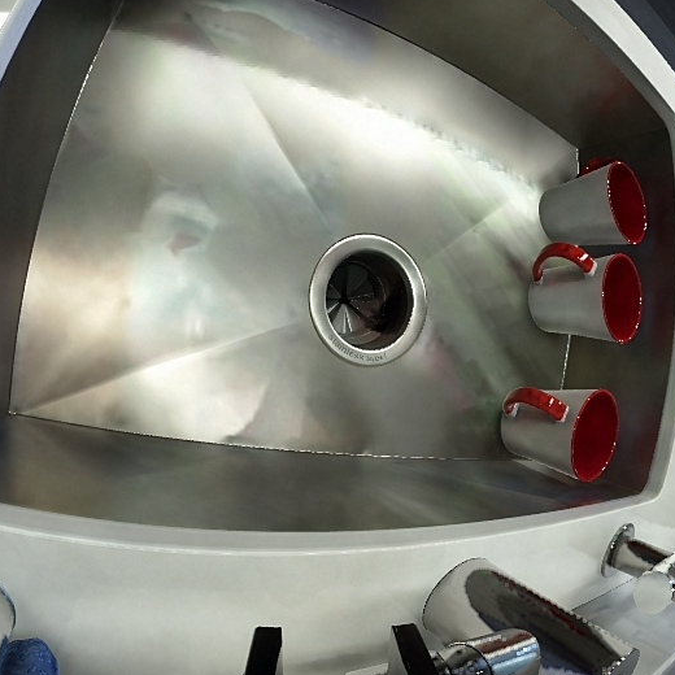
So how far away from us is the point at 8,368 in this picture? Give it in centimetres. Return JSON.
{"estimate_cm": 23.8}
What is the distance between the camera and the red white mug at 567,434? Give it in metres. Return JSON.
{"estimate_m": 0.348}
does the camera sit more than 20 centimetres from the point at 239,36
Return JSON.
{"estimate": true}
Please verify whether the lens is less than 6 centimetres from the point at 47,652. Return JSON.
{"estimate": false}
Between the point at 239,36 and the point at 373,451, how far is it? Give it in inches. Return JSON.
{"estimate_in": 15.1}
